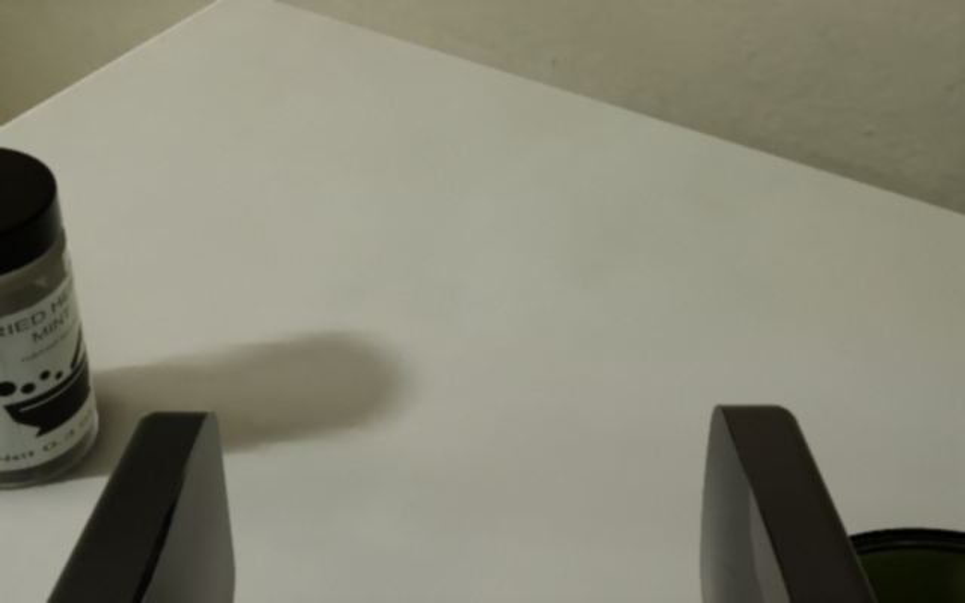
Prompt: I want to point straight at the surface at (x=82, y=502). In my camera view, up or down?
Response: Down.

Prompt: Measure the sideways offset of the surface at (x=863, y=336) from the jaws. In millimetres, please.
Response: 136 millimeters right.

Prompt: Relative to my gripper, is the surface at (x=82, y=502) on the left or the right?
Response: Left.

Prompt: Tell me how far the end effector's fingertips are from the surface at (x=493, y=478). In millimetres, please.
Response: About 240 millimeters.

